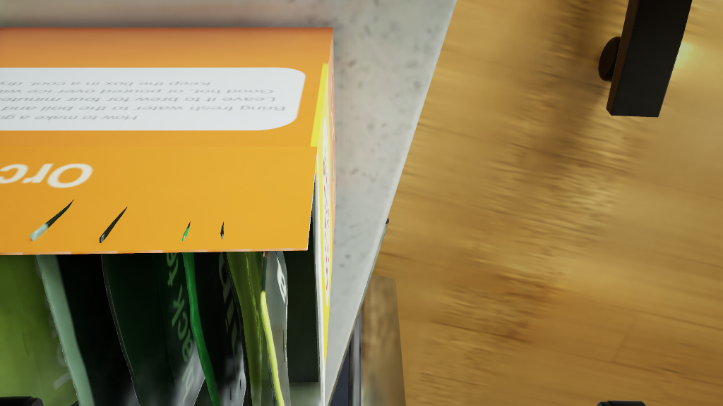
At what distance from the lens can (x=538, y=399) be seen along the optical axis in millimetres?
1534

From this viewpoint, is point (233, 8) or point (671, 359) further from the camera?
point (671, 359)

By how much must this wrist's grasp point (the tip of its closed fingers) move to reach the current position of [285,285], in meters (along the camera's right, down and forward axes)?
(-0.008, -0.016, 0.009)

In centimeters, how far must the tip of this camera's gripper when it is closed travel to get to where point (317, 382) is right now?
5.9

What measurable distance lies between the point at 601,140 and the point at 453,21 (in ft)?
1.141

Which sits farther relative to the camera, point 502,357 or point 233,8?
point 502,357

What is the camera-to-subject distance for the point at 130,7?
0.792 ft

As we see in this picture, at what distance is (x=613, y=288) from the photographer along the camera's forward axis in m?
1.398

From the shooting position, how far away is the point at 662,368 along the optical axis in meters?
1.494

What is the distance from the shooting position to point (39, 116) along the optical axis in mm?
167

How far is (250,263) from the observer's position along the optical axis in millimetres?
159

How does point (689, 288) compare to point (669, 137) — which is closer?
point (669, 137)

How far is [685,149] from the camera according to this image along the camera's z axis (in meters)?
1.258

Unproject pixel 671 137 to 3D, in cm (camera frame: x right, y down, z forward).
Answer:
(55.1, -11.6, 124.7)

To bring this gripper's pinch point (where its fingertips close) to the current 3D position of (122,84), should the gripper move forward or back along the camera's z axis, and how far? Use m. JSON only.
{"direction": "forward", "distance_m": 0.064}

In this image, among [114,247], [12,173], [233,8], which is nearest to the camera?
[114,247]

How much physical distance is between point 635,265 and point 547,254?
0.178 meters

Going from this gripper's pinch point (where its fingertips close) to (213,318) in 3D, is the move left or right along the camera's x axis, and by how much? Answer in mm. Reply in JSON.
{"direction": "left", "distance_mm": 23}

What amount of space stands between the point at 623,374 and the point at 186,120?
4.978 ft

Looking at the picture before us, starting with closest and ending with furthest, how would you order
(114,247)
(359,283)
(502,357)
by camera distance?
(114,247), (359,283), (502,357)

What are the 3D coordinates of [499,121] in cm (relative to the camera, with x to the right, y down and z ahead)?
(24.2, -14.3, 123.1)

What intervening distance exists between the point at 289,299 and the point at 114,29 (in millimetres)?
131

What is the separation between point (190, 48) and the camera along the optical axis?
221 mm

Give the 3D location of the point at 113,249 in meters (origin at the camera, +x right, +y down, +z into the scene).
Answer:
(-0.042, 0.008, 0.119)

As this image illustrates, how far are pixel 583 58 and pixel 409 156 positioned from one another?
13.36 inches

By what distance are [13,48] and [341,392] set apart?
2.679 feet

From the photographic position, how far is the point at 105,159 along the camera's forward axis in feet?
0.480
